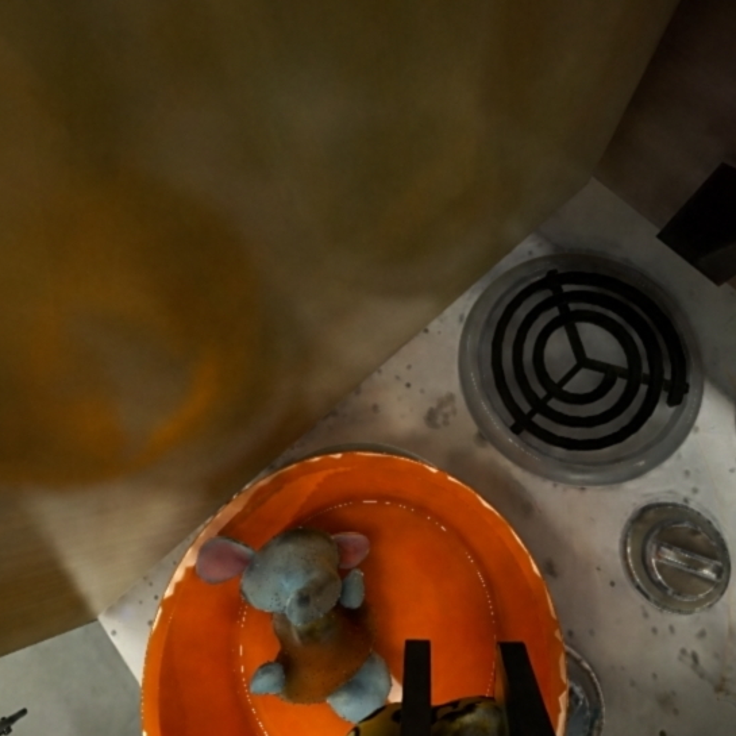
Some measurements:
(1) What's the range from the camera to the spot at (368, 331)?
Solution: 213 mm
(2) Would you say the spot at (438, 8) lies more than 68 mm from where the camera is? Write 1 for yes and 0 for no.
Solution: 1
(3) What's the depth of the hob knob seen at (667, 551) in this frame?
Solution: 209 mm
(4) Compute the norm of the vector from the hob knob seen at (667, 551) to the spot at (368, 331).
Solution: 176 mm
